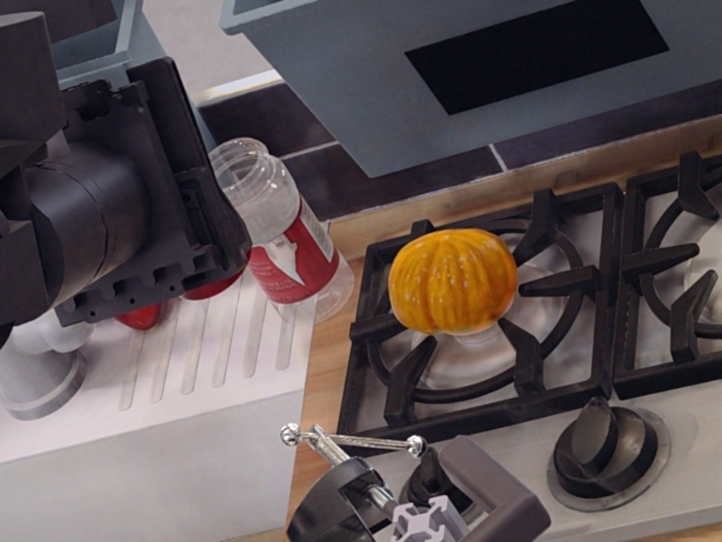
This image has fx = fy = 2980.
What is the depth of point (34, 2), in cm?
125.0
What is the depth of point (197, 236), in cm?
130.5
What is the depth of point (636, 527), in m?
1.290
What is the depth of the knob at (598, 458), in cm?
133.4
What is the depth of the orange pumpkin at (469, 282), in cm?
137.5
